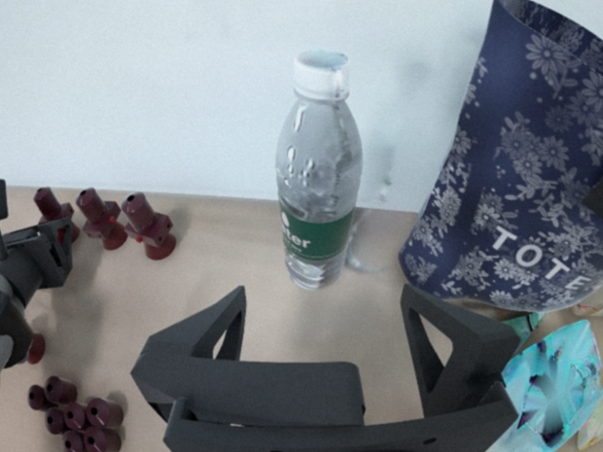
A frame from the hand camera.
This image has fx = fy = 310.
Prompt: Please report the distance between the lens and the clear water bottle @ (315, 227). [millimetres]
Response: Roughly 219 mm

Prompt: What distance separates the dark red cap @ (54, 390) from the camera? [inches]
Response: Roughly 8.0 in

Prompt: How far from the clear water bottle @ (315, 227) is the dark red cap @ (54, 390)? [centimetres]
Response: Roughly 30.7 cm

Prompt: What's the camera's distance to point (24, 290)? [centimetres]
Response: Roughly 21.7 cm

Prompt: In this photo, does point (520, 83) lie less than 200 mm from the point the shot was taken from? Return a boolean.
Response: True

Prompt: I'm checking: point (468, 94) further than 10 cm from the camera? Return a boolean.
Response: True

